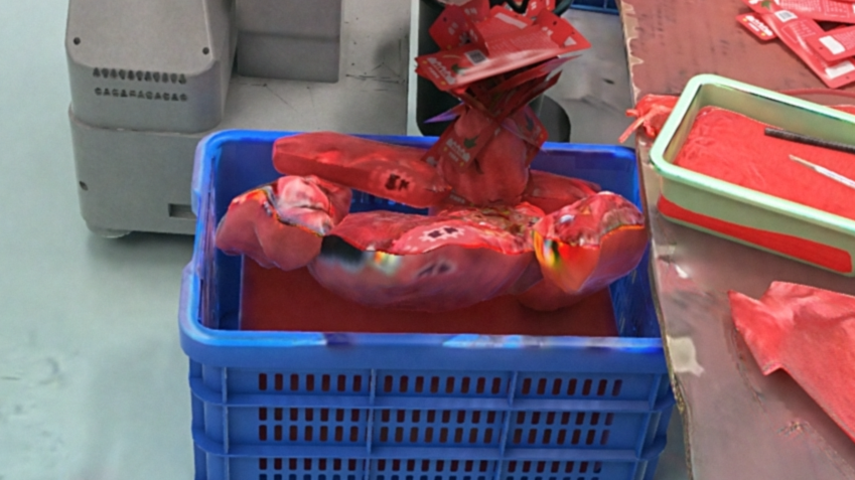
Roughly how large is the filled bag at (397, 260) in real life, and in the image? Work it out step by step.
True size ≈ 25.7 cm
Edge pixels: (320, 253), (522, 273)
Size in the image = √((522 − 320)² + (273 − 253)²) = 203 px
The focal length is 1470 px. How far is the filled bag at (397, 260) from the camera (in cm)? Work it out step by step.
Distance from the camera = focal length × true size ÷ size in the image = 1470 × 25.7 ÷ 203 = 186.1 cm
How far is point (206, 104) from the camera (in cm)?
212.7
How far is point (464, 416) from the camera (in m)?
1.956
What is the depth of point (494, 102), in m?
1.924
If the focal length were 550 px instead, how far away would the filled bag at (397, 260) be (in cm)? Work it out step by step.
Distance from the camera = focal length × true size ÷ size in the image = 550 × 25.7 ÷ 203 = 69.6 cm
